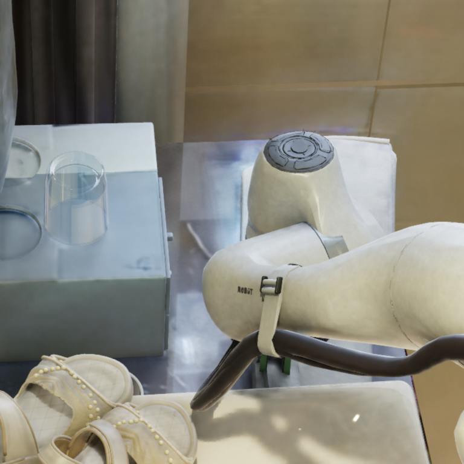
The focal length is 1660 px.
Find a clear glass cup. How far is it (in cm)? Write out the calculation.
Position in the image: (72, 172)
Opposite edges: (76, 151), (76, 245)
Size in the image = 245 - 151 = 94 px
Actual size ≈ 10.5 cm
Distance = focal length · actual size / size in the image = 1660 · 10.5 / 94 = 185.4 cm
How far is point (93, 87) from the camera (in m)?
2.186
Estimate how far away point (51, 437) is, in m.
1.640
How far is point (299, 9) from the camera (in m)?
2.295
